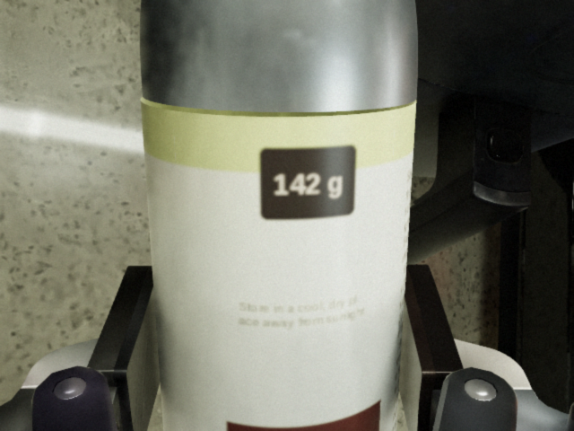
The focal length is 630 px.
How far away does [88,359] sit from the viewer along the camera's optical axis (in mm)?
117

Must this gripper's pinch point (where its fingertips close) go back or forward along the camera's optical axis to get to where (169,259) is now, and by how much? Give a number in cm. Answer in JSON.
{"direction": "back", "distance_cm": 3.4}

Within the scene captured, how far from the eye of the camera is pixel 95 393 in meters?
0.100

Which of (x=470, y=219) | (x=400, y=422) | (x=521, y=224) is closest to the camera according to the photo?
(x=470, y=219)

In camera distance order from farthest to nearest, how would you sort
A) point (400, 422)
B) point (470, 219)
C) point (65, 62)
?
point (400, 422) → point (65, 62) → point (470, 219)

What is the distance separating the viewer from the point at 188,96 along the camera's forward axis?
0.338 feet

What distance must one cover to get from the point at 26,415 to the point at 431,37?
18.9 cm

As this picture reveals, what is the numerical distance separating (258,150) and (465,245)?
0.380 meters

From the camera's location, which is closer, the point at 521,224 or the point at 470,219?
the point at 470,219

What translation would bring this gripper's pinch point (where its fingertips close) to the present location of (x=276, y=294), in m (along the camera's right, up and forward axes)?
(0.000, 0.004, -0.041)

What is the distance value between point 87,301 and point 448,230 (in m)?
0.200

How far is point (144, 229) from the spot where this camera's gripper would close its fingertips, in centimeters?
23.7

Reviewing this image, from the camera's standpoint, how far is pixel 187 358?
0.120 m

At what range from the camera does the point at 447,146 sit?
0.290m

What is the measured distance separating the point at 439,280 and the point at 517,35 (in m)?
0.246

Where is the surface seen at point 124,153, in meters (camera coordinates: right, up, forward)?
(-0.096, 0.037, 0.374)

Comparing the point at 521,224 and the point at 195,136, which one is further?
the point at 521,224

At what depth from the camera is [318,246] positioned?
0.107 meters

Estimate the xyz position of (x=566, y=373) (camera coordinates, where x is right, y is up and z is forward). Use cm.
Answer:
(17.6, -9.9, 40.0)

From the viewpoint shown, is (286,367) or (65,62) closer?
(286,367)

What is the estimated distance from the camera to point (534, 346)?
42.7cm

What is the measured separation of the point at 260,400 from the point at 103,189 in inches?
10.83

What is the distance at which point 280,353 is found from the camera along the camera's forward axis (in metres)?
0.112

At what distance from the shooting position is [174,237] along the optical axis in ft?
0.373

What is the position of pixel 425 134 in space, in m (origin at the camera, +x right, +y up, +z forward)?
(0.073, 0.042, 0.332)

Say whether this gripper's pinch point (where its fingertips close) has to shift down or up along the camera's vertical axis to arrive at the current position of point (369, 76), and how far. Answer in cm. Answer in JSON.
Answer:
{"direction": "up", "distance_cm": 4.0}

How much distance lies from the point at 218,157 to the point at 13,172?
0.283 meters
